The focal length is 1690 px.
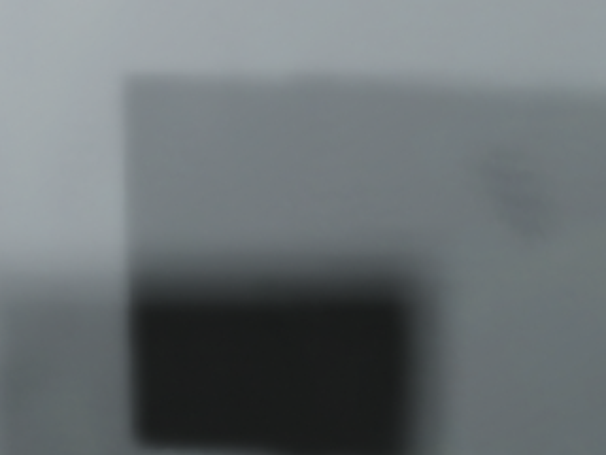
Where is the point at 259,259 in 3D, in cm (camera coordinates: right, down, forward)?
(-0.3, 0.2, 10.7)

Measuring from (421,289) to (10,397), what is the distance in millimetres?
29

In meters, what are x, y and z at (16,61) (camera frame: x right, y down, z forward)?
(-0.018, -0.010, 0.106)

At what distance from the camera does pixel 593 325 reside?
103 mm

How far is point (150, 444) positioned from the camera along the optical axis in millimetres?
112

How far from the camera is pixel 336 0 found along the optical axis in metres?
0.101

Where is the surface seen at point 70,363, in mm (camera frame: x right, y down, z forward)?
(-15, 9, 111)

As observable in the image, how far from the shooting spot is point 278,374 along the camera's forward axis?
0.109m

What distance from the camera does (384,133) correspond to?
0.337ft

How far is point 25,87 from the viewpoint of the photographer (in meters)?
0.106

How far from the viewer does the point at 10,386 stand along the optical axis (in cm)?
11.3

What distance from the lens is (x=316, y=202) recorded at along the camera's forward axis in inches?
4.12

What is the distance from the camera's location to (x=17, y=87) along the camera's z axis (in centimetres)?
10.7
